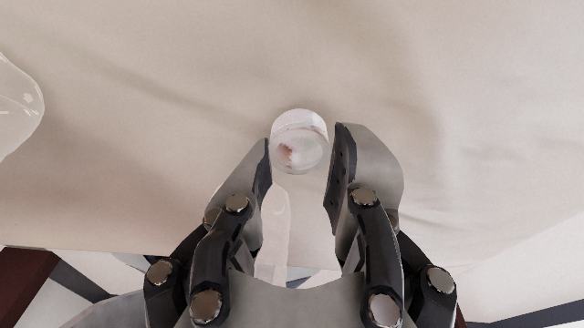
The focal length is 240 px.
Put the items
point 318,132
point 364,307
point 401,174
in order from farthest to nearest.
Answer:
point 318,132
point 401,174
point 364,307

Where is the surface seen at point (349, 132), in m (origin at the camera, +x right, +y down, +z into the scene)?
(0.022, -0.012, 0.092)

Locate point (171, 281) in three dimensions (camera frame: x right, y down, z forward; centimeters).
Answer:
(-3.8, 3.7, 7.6)

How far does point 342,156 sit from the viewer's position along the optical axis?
99 mm

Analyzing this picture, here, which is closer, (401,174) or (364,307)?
(364,307)

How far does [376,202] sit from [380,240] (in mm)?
14

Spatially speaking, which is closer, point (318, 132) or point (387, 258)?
point (387, 258)

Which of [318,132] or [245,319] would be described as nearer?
[245,319]

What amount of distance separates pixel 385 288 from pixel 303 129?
7.4 centimetres

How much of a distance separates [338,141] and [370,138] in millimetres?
13

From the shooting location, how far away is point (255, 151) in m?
0.114

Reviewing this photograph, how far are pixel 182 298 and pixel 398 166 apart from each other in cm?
8.1

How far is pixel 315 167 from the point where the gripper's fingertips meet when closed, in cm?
1.6

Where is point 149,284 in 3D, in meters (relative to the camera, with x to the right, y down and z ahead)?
(-0.045, 0.038, 0.076)

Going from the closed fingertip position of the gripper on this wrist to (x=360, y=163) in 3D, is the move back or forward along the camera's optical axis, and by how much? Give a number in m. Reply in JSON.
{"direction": "back", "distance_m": 0.049}

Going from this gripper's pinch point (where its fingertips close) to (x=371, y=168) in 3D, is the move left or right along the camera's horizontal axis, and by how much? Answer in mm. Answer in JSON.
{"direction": "right", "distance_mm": 24}

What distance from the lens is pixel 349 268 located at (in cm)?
8.8

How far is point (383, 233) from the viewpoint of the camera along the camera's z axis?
7.0 centimetres

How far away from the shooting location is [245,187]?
10.1cm

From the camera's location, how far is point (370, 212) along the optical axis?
0.075 meters

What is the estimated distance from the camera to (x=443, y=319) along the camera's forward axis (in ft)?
0.219

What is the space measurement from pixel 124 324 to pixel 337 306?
1.837 ft

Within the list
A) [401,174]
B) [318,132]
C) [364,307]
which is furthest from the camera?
[318,132]

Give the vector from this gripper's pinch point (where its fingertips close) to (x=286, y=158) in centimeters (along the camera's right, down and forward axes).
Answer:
(-0.7, 0.8, 1.1)

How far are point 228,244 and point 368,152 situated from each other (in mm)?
56

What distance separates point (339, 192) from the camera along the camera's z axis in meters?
0.113

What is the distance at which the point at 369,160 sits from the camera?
84 millimetres
